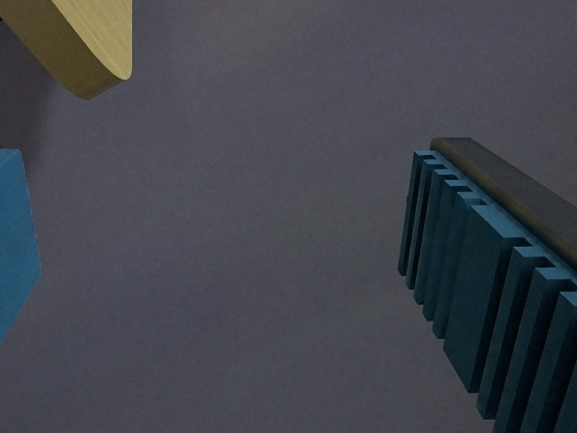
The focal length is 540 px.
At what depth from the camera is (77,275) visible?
0.252 meters

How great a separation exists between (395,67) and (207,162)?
9.7 cm

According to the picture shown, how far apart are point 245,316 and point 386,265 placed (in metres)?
0.051

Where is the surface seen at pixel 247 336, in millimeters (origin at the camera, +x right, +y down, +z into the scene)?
(-14, 40, 183)

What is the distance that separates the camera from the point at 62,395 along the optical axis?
0.647 ft

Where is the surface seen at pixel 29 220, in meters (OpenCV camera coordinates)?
(-0.040, 0.001, 0.079)

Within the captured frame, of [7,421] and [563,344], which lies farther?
[7,421]

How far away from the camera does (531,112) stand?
8.06 inches

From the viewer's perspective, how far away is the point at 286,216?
21.9 centimetres

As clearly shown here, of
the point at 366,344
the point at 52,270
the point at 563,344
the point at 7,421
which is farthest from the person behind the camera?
the point at 52,270

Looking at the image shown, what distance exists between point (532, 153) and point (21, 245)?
6.52 inches

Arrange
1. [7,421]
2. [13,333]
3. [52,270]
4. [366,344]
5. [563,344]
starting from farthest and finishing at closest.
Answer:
[52,270]
[13,333]
[7,421]
[366,344]
[563,344]

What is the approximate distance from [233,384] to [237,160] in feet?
0.377

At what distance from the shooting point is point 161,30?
349mm

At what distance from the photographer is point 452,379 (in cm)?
15.5

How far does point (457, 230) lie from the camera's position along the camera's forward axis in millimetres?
67

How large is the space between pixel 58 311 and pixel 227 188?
95 mm

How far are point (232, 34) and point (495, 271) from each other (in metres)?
0.274

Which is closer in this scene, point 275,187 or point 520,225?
point 520,225

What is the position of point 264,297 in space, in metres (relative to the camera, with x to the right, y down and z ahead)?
(-0.009, 0.028, 0.191)

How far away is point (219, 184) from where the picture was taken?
252mm

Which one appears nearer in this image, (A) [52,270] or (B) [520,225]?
(B) [520,225]

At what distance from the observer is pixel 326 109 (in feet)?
0.828
